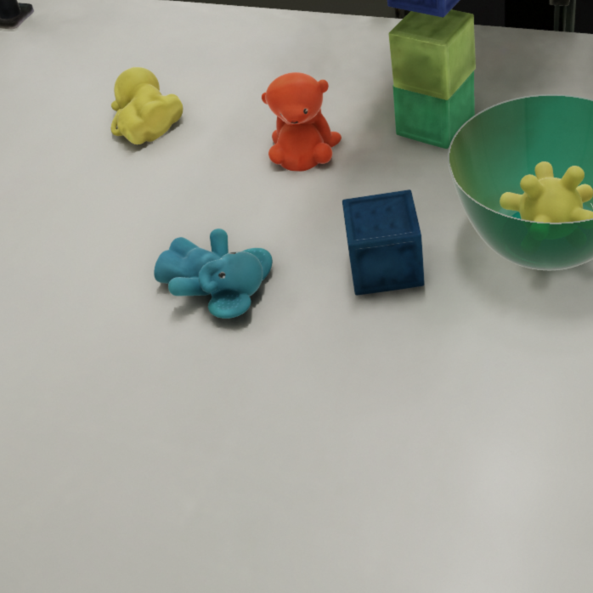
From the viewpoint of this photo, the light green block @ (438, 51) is 75.3 cm away.
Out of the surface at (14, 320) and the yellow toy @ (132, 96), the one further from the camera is the yellow toy @ (132, 96).
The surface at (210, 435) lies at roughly 64.8 cm from the camera.
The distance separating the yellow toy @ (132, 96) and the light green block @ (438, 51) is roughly 31.8 cm.
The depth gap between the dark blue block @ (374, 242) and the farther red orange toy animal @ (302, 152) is 14.9 cm.
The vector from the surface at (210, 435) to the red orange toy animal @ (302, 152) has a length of 29.5 cm.
